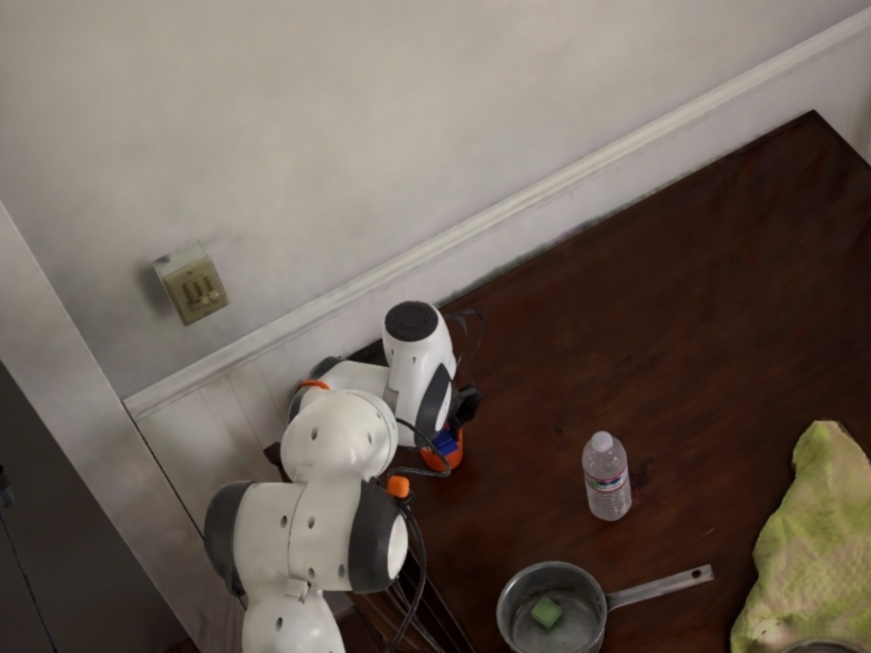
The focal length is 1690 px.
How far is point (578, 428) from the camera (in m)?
2.60
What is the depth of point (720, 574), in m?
2.44
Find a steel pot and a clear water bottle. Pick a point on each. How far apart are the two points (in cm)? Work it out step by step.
Steel pot: pixel (581, 634), depth ~ 241.7 cm
Clear water bottle: pixel (614, 483), depth ~ 241.0 cm
Gap across the image ~ 22.2 cm
Depth gap = 241.7 - 241.0 = 0.7 cm
Straight-line distance = sqrt(gap across the image**2 + depth gap**2) = sqrt(22.2**2 + 0.7**2) = 22.2 cm
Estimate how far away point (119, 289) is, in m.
2.37
